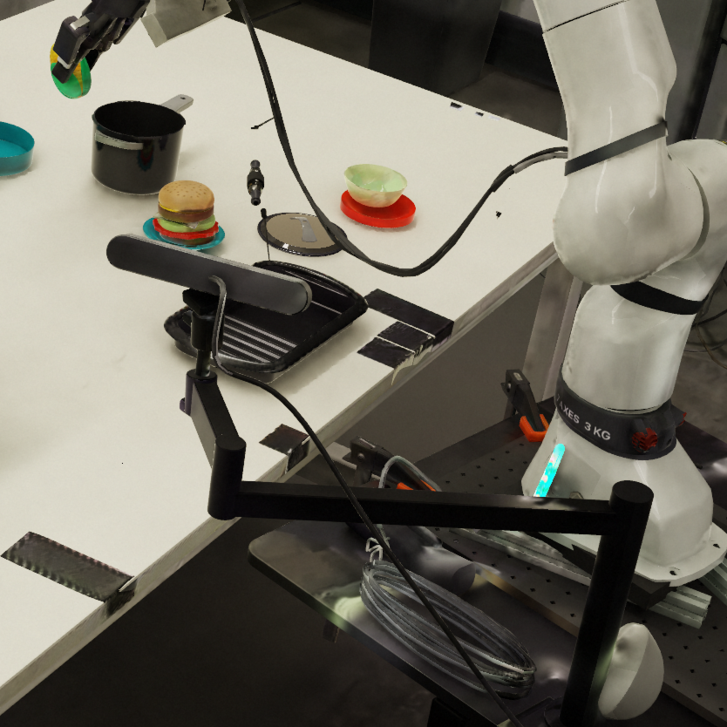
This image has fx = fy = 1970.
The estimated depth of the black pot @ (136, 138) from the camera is 2.43 m.
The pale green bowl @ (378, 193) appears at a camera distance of 2.52 m.
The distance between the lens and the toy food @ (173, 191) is 2.36 m.
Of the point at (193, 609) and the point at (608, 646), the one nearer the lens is the point at (608, 646).
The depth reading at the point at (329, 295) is 2.30 m.
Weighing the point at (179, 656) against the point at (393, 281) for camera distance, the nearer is the point at (393, 281).
